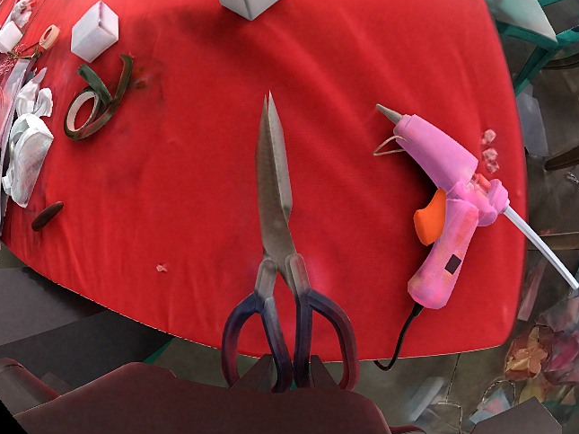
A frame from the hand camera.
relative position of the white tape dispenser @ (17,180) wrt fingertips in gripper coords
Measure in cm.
Left 31.3 cm, up 9.4 cm, forward 4.7 cm.
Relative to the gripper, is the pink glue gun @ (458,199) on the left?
No.
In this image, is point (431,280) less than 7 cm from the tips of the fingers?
No.
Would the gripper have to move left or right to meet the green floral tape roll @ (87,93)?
Left.
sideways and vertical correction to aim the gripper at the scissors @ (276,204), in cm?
Left 0.6 cm, up 8.5 cm.
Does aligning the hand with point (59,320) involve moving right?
No.
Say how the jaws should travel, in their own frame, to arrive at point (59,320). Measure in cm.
Left 25.1 cm, down 5.2 cm, forward 3.1 cm.
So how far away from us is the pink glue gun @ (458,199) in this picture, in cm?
15.8 cm.
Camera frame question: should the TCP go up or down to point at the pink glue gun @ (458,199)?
Up.
